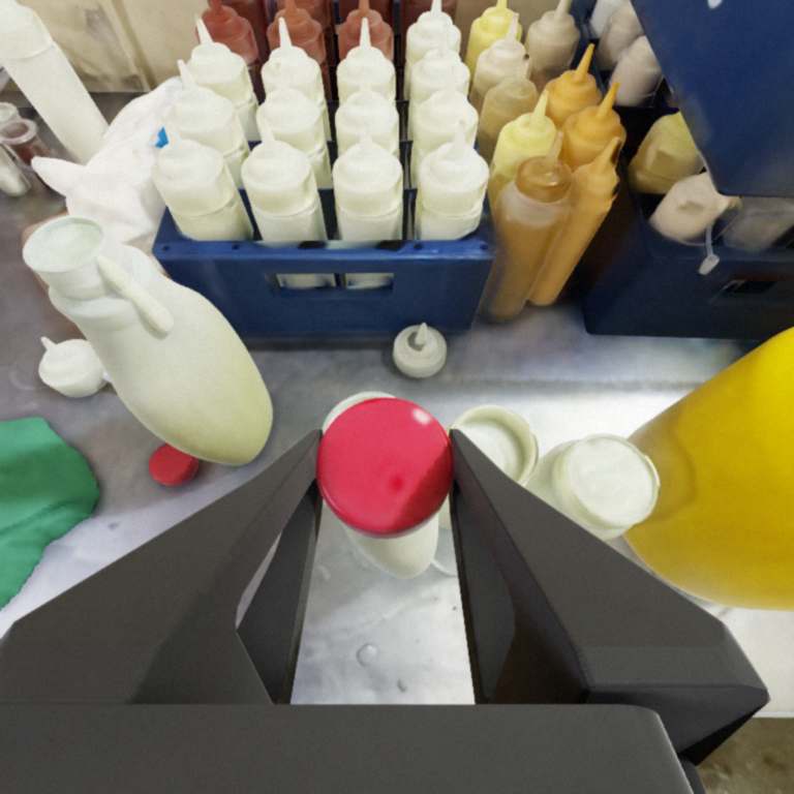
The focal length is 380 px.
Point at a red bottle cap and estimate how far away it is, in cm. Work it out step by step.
Position in the image: (392, 492)
Edge pixels: (336, 417), (435, 516)
Apparent span = √((435 - 336)² + (516 - 417)²) = 140 px
Actual span ≈ 3.8 cm
Depth = focal length × actual span / apparent span = 380 × 3.8 / 140 = 10.3 cm
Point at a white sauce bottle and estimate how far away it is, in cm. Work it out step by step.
Position in the image: (196, 183)
Edge pixels: (164, 201), (227, 166)
Apparent span = √((227 - 164)² + (201 - 166)²) = 72 px
Actual span ≈ 5.5 cm
Depth = focal length × actual span / apparent span = 380 × 5.5 / 72 = 29.0 cm
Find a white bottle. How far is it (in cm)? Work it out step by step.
Position in the image: (47, 81)
Edge pixels: (39, 114), (81, 82)
Apparent span = √((81 - 39)² + (114 - 82)²) = 53 px
Actual span ≈ 6.0 cm
Depth = focal length × actual span / apparent span = 380 × 6.0 / 53 = 43.0 cm
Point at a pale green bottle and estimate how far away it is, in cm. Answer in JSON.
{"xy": [153, 346], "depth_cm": 19.8}
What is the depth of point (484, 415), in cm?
23.0
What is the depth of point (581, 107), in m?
0.355
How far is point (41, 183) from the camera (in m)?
0.494
